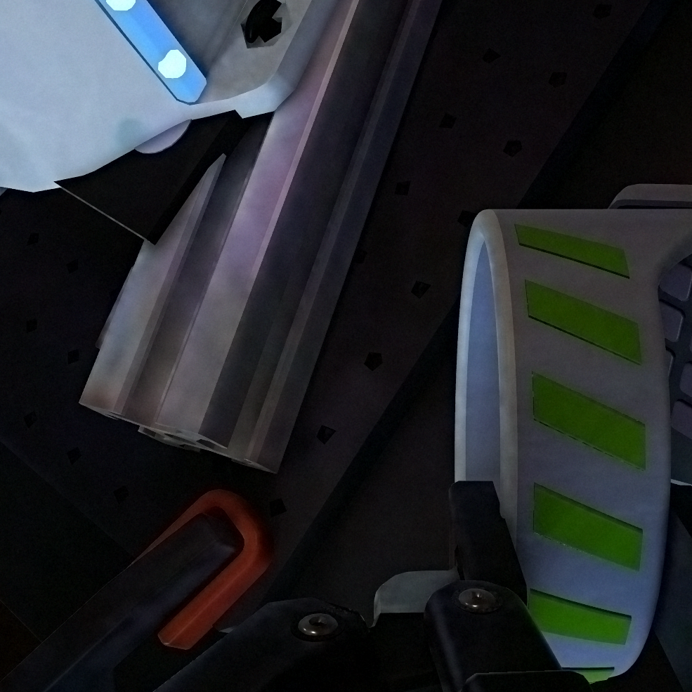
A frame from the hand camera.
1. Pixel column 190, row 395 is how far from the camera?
280 millimeters
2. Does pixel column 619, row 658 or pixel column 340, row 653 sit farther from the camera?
pixel column 619, row 658
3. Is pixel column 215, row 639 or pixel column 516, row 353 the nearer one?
pixel column 516, row 353
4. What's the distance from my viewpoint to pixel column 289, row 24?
303 millimeters
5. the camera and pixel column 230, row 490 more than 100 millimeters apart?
yep
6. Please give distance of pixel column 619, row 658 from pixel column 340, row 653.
73 millimeters
